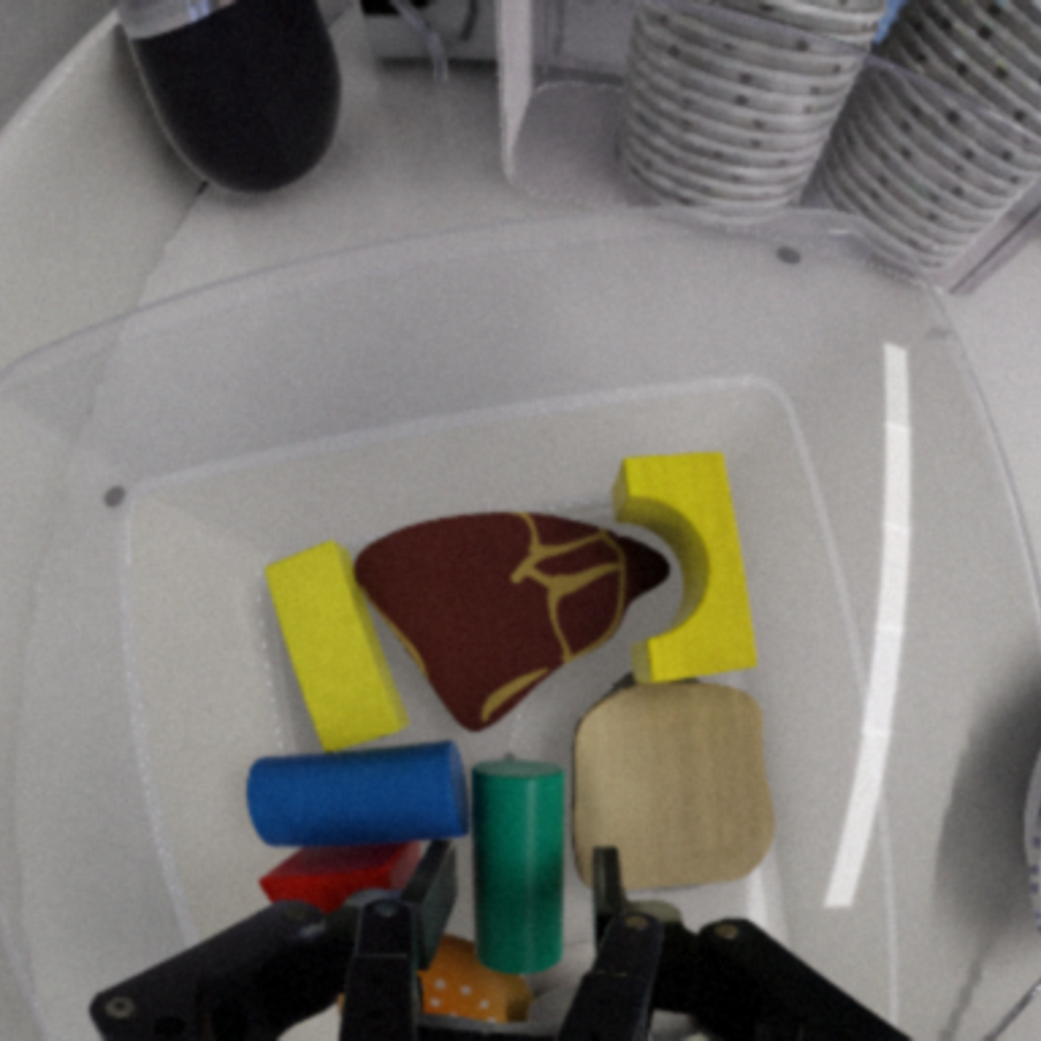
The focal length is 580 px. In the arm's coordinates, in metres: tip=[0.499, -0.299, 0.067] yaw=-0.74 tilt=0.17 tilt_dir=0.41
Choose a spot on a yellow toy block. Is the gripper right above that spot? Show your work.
Yellow toy block: at (356, 660)
Spot straight below the gripper: (528, 851)
Error right in the image ≈ -0.050 m
Error up in the image ≈ 0.061 m
Image right, in the arm's axes = (cos(yaw), sin(yaw)) = (cos(-0.74), sin(-0.74)) = (0.738, -0.674)
Image up, in the arm's axes = (-sin(yaw), cos(yaw)) = (0.674, 0.738)
Move = error right * image right + error up * image up = -0.050 * (0.738, -0.674) + 0.061 * (0.674, 0.738) = (0.004, 0.079) m
Goal = tip + move = (0.499, -0.299) + (0.004, 0.079) = (0.503, -0.220) m
Length of the move = sqrt(0.004^2 + 0.079^2) = 0.079 m
Lined up (within 0.02 m)? 0.079 >= 0.02, so no
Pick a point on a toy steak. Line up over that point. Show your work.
Toy steak: at (527, 576)
Spot straight below the gripper: (528, 851)
Error right in the image ≈ 0.000 m
Error up in the image ≈ 0.088 m
Image right, in the arm's axes = (cos(yaw), sin(yaw)) = (cos(-0.74), sin(-0.74)) = (0.738, -0.674)
Image up, in the arm's axes = (-sin(yaw), cos(yaw)) = (0.674, 0.738)
Move = error right * image right + error up * image up = 0.000 * (0.738, -0.674) + 0.088 * (0.674, 0.738) = (0.059, 0.065) m
Goal = tip + move = (0.499, -0.299) + (0.059, 0.065) = (0.558, -0.234) m
Length of the move = sqrt(0.059^2 + 0.065^2) = 0.088 m
Lined up before moving (within 0.02 m)? 0.088 >= 0.02, so no
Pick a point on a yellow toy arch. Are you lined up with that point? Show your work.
Yellow toy arch: at (670, 486)
Spot straight below the gripper: (528, 851)
Error right in the image ≈ 0.040 m
Error up in the image ≈ 0.111 m
Image right, in the arm's axes = (cos(yaw), sin(yaw)) = (cos(-0.74), sin(-0.74)) = (0.738, -0.674)
Image up, in the arm's axes = (-sin(yaw), cos(yaw)) = (0.674, 0.738)
Move = error right * image right + error up * image up = 0.040 * (0.738, -0.674) + 0.111 * (0.674, 0.738) = (0.104, 0.055) m
Goal = tip + move = (0.499, -0.299) + (0.104, 0.055) = (0.603, -0.244) m
Length of the move = sqrt(0.104^2 + 0.055^2) = 0.118 m
Lined up (within 0.02 m)? 0.118 >= 0.02, so no
